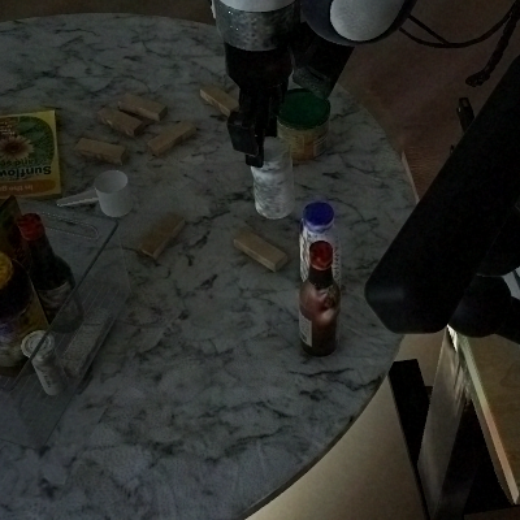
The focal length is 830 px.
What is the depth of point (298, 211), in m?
1.186
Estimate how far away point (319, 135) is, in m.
1.228
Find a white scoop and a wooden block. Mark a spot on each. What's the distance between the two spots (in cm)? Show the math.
White scoop: at (118, 186), depth ≈ 118.4 cm
Wooden block: at (112, 155), depth ≈ 122.8 cm
Offset across the image ≈ 5.5 cm
Depth offset = 122.8 - 118.4 = 4.4 cm
Distance = sqrt(offset across the image^2 + depth offset^2) = sqrt(5.5^2 + 4.4^2) = 7.0 cm
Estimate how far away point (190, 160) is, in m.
1.249
